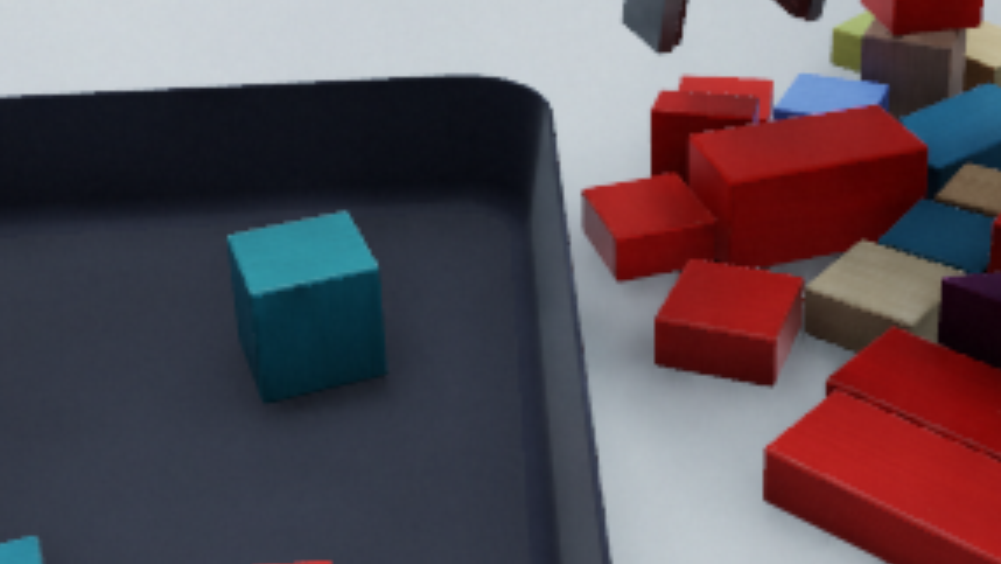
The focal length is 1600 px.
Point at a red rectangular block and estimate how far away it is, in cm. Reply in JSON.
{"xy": [918, 492], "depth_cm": 31.8}
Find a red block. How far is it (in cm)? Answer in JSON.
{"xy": [635, 243], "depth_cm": 41.6}
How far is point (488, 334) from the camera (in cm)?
39.4
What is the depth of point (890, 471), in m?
0.32
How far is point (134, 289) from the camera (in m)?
0.42
